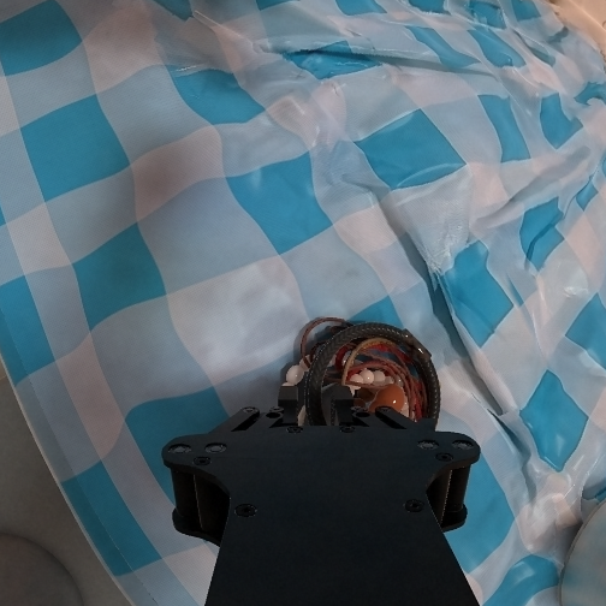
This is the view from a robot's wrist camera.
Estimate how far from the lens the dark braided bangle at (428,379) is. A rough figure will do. The camera is 19 centimeters from the dark braided bangle at (428,379).
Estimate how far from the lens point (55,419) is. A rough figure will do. The camera is 15 centimeters from point (55,419).
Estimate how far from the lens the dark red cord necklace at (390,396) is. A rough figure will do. The camera is 18 centimeters from the dark red cord necklace at (390,396).
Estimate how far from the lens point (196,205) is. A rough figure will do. The camera is 20 centimeters from point (196,205).
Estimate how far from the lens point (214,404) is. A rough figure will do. The camera is 18 centimeters from point (214,404).
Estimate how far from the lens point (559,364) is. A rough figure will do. The camera is 25 centimeters from point (559,364).
